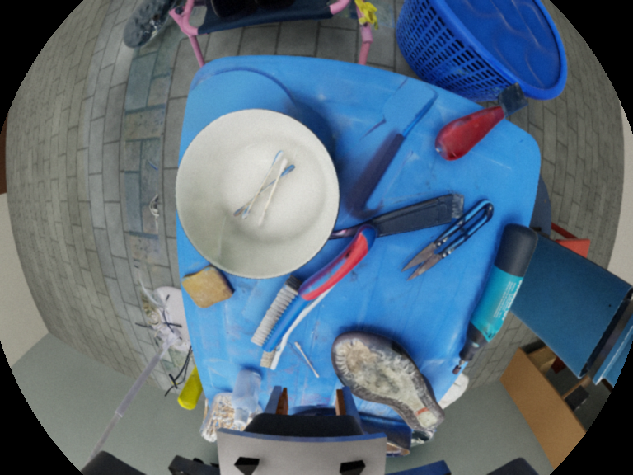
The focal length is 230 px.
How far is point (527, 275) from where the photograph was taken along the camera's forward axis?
268mm

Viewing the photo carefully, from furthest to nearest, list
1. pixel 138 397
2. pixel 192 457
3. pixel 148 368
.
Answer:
pixel 138 397 > pixel 192 457 > pixel 148 368

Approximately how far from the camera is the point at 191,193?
0.496 feet

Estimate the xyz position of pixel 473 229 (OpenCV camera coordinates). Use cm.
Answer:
(16.0, -0.8, 19.6)

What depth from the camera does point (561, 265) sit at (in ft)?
0.68

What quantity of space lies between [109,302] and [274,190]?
53.17 inches

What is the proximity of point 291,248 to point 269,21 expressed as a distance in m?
0.38

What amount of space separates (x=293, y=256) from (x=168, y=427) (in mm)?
1529

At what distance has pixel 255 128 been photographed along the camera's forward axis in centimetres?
15.2

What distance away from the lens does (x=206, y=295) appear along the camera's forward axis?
220 millimetres

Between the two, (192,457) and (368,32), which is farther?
(192,457)

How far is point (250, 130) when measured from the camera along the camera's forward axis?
0.15 metres

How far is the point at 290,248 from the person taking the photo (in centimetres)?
18.1

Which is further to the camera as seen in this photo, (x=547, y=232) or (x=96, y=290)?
(x=96, y=290)

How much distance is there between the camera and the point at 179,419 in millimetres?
889

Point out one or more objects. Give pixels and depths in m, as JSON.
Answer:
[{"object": "white enamel pot", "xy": [297, 225], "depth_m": 0.200}, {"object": "red-handled scraper", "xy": [464, 129], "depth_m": 0.154}, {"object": "pink folding chair", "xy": [250, 16], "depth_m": 0.249}, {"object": "worn shoe", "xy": [381, 378], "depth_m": 0.214}]

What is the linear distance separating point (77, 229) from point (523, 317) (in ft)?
5.61

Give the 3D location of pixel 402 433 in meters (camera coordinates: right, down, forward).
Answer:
(0.152, 0.346, 0.281)
